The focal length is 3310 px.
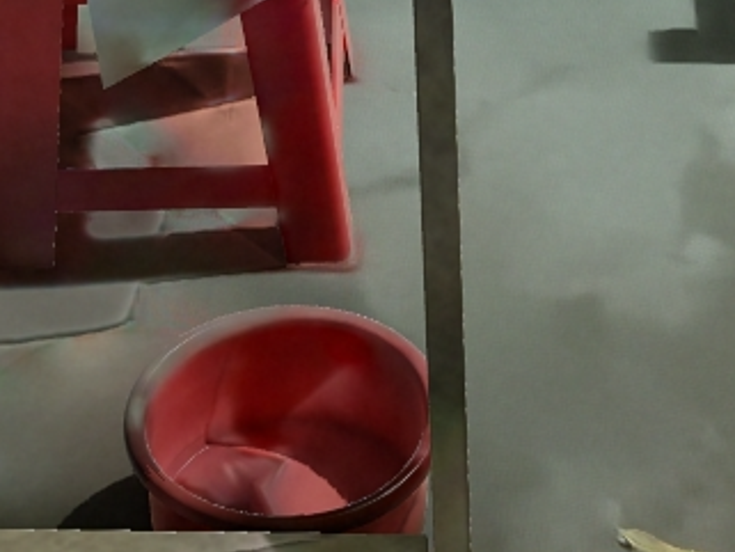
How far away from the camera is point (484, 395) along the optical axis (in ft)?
9.337

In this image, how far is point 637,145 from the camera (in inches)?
121.75

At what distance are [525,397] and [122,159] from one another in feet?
1.624

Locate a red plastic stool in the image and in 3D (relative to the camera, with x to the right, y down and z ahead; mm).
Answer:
[19,53], at (-300, -192, 2848)

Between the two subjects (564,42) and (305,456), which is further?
(564,42)

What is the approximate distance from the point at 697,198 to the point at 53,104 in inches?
23.65

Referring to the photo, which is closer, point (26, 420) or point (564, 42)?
point (26, 420)

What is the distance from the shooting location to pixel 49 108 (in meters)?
2.882

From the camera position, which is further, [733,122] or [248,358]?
[733,122]

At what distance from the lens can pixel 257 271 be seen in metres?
2.974

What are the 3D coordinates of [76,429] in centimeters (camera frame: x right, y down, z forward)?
(-24.9, 13.1, 282.8)

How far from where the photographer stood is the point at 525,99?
10.329 ft

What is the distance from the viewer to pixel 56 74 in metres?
2.861

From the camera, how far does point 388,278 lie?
9.719ft

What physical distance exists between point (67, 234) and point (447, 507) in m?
0.805

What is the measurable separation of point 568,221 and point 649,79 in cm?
22.3

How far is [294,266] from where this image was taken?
297.8 centimetres

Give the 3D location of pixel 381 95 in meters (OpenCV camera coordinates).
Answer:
(0.013, -0.173, 3.160)
